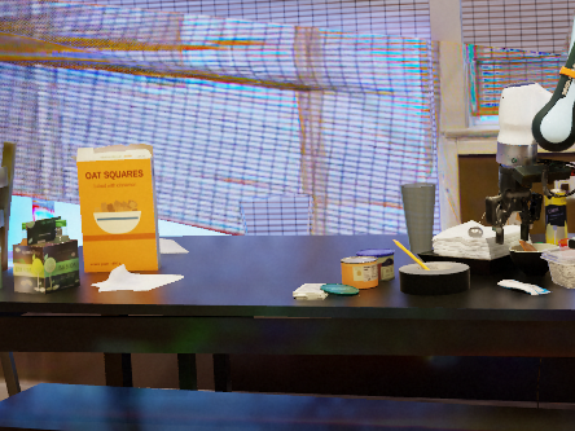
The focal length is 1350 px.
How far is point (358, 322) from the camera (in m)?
2.859
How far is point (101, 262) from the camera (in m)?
3.433
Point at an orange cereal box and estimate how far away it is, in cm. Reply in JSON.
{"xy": [108, 214], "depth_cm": 342.3}
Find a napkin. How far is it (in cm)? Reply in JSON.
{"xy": [148, 282], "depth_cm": 322.8}
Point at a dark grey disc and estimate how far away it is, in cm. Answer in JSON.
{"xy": [450, 278], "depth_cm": 291.1}
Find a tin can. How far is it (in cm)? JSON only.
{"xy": [359, 271], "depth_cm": 301.7}
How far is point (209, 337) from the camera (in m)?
2.964
